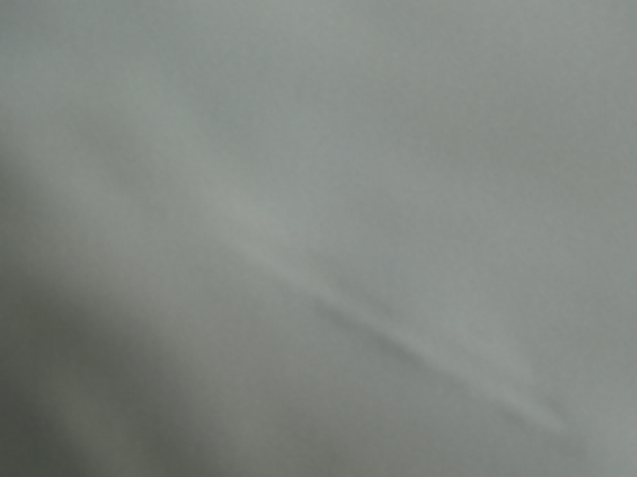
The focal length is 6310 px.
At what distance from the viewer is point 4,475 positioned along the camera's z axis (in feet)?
14.55

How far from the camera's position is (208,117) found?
4.04 meters

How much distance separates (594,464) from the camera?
400.4 cm

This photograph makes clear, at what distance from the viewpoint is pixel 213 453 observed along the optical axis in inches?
167.65

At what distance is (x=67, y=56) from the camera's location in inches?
161.10

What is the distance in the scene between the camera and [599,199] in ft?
12.61
